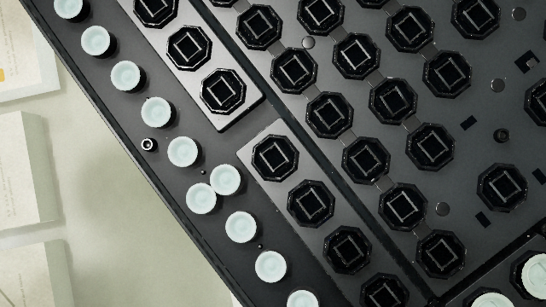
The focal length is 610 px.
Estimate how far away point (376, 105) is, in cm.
19.8
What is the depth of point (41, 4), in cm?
21.2
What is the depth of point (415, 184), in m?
0.196
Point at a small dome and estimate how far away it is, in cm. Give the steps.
Location: (270, 263)
Edges: (270, 250), (270, 282)
Span in the image = 282 - 250 = 32 px
Actual span ≈ 1.0 cm
Depth = focal length · actual span / span in the image = 610 · 1.0 / 32 = 19.1 cm
